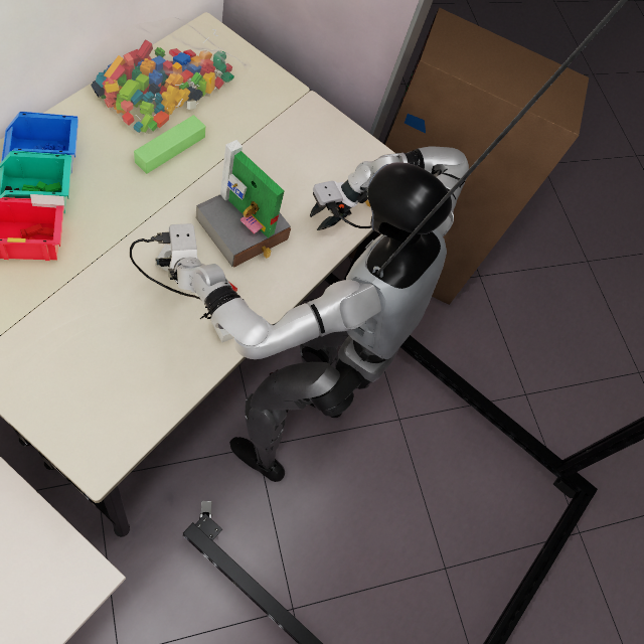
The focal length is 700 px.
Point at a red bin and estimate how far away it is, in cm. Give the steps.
Position in the image: (12, 210)
Endpoints: (31, 259), (32, 194)
Size in pixels = sqrt((32 - 31)^2 + (259 - 194)^2) = 65 px
Real size ≈ 13.7 cm
Depth = focal length * real size / size in pixels = 700 * 13.7 / 65 = 147.5 cm
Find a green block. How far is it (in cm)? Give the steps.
Position in the image: (178, 133)
Endpoints: (136, 164), (203, 123)
Size in pixels = sqrt((203 - 136)^2 + (164 - 123)^2) = 79 px
Real size ≈ 19.1 cm
Depth = focal length * real size / size in pixels = 700 * 19.1 / 79 = 169.2 cm
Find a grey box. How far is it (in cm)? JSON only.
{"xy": [224, 225], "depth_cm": 156.7}
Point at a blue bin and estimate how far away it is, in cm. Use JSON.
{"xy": [44, 130], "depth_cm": 160.3}
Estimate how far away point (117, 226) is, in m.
1.571
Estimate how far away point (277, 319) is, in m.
1.546
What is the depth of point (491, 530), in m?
2.207
